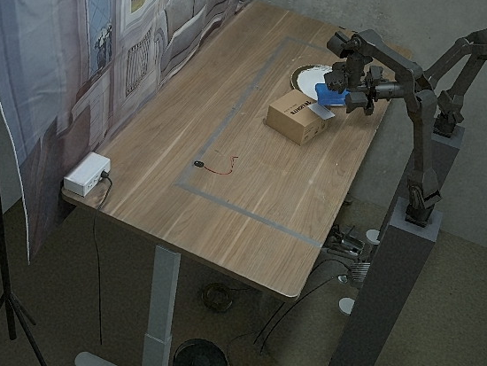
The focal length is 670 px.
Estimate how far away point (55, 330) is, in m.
2.577
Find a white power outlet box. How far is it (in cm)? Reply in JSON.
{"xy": [88, 166], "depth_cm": 195.6}
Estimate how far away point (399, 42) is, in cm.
280.8
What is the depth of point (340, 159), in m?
2.190
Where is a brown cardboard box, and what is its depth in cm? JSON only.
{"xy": [284, 111], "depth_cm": 220.8}
